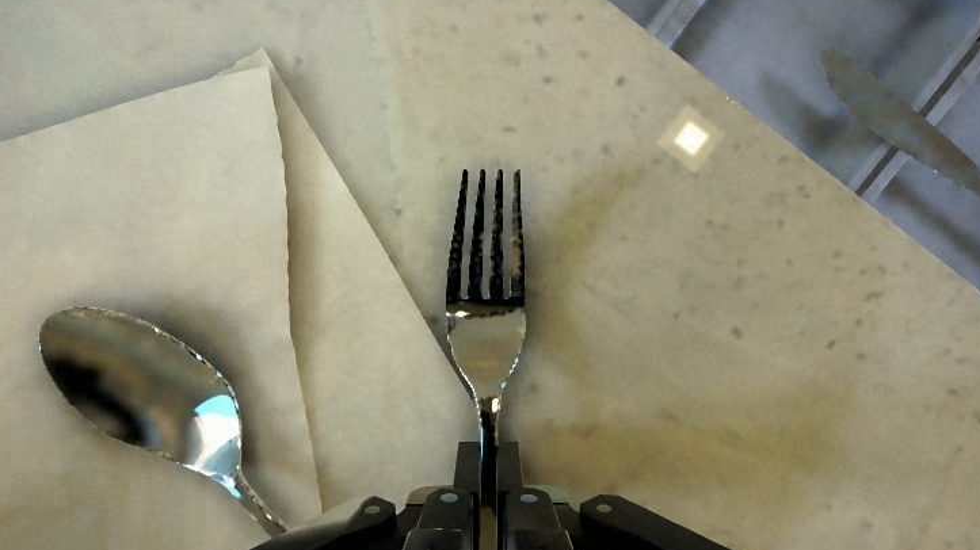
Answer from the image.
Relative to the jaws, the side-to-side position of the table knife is 20.1 cm right.
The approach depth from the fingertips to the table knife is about 12.2 cm.
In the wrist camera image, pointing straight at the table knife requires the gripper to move up.
